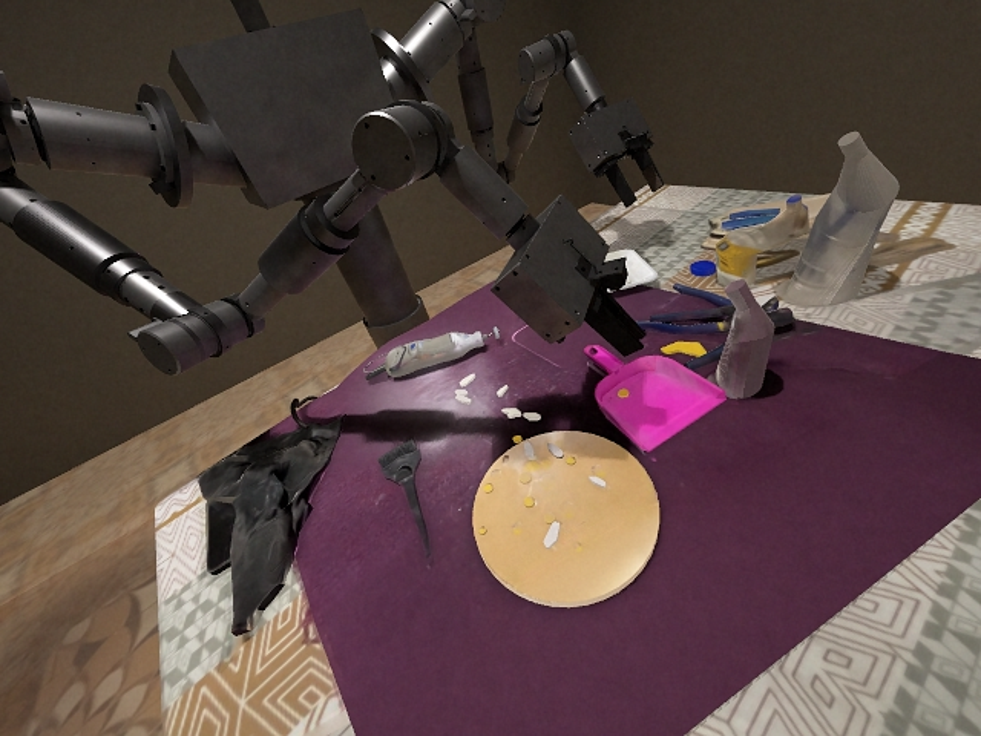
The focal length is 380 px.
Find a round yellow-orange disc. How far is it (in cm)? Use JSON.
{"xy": [615, 554], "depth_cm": 37.8}
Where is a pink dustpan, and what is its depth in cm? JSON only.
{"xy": [638, 414], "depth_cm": 51.0}
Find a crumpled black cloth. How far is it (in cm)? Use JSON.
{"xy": [258, 560], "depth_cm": 47.1}
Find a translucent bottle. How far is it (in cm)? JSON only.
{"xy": [731, 370], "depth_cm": 47.1}
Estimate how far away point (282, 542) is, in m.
0.47
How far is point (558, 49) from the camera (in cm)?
66.9
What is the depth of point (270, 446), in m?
0.64
